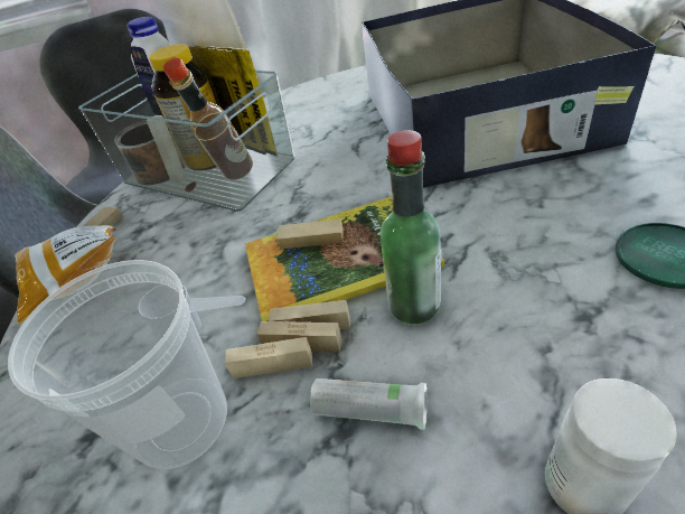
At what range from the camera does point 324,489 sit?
0.32 metres

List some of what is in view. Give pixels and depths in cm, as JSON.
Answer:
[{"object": "dark box", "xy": [431, 64], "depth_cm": 78.2}, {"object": "block", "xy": [271, 356], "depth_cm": 38.8}, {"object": "clear case", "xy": [257, 157], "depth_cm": 60.4}]

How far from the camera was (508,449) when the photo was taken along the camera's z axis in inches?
12.89

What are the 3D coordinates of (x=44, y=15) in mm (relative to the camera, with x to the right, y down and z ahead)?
(-950, -768, 1437)

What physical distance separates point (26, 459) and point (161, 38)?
0.55m

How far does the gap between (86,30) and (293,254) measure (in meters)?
1.32

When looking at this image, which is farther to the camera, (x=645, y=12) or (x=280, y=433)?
(x=645, y=12)

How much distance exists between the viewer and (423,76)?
2.604ft

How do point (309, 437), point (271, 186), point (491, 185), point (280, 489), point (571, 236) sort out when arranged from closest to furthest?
point (280, 489)
point (309, 437)
point (571, 236)
point (491, 185)
point (271, 186)

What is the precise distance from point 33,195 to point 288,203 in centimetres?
78.5

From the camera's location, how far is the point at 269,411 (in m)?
0.38

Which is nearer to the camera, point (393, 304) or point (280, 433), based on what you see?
point (280, 433)

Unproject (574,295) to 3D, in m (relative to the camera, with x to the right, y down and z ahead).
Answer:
(0.212, 0.035, 0.420)

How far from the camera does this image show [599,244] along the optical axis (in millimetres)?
461

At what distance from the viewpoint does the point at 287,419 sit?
14.56 inches

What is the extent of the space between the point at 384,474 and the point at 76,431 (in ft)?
0.90

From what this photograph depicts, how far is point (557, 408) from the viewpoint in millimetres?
345

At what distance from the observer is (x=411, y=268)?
1.209 ft
